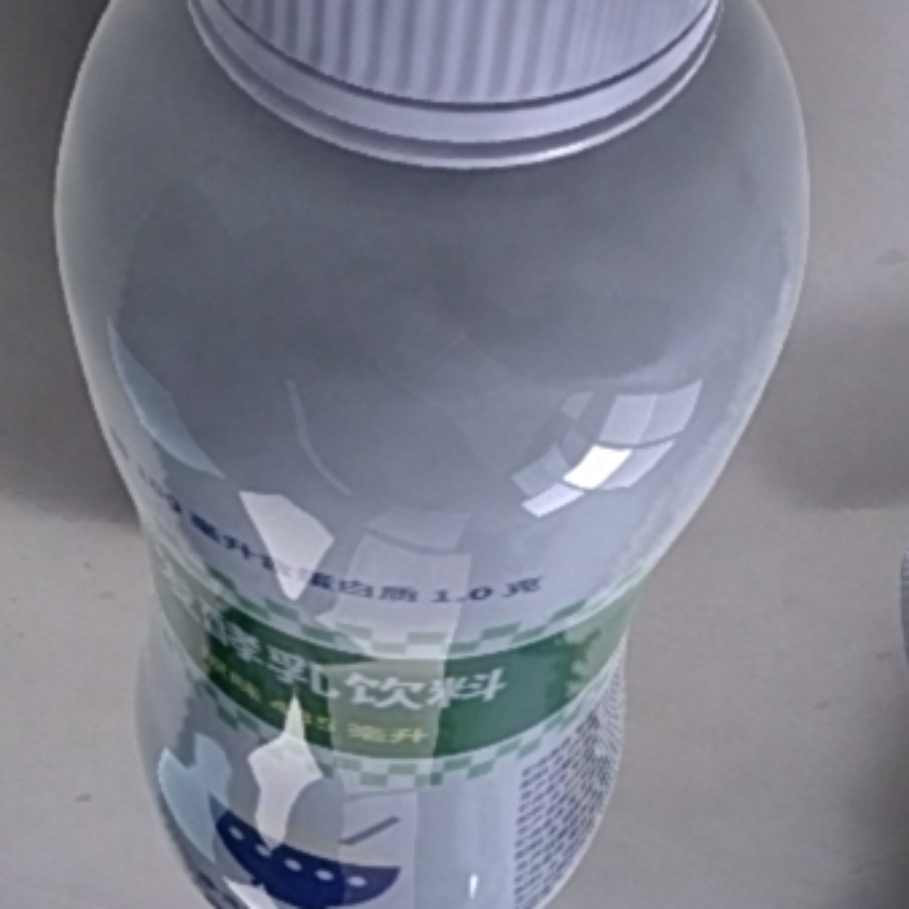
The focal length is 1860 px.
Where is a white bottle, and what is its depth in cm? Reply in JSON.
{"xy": [385, 670], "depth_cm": 17.0}
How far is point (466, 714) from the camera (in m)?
0.181
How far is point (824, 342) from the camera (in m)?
0.245
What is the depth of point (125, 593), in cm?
28.2
